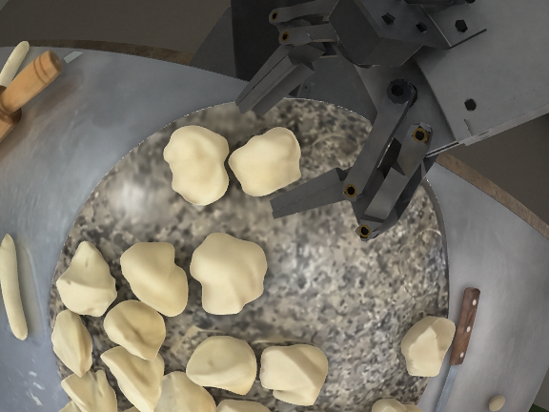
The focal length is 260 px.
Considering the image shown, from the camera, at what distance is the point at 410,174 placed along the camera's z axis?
91 millimetres

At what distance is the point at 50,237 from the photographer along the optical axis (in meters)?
0.198

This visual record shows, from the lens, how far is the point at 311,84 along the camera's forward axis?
704 millimetres

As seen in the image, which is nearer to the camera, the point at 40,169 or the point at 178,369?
the point at 178,369

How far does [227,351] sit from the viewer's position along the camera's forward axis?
0.165m

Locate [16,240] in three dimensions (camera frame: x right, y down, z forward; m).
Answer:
(-0.298, 0.036, 0.192)

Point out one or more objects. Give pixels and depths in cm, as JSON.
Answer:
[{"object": "light wooden rolling pin", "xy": [45, 62], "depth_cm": 17.4}]

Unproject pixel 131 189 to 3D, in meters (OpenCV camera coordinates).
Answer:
(-0.120, -0.015, 0.194)

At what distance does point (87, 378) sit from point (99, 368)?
0.060 feet

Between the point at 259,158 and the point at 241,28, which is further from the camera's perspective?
the point at 241,28

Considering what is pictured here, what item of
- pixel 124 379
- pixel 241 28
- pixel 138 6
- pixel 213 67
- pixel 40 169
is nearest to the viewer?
pixel 124 379

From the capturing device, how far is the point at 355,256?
20.3 cm

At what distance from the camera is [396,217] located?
12.6 cm

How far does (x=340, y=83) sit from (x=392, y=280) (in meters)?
0.681

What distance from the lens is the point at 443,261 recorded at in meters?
0.209

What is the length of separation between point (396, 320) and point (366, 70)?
0.666 feet

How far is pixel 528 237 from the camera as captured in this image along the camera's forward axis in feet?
0.807

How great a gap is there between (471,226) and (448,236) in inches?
1.62
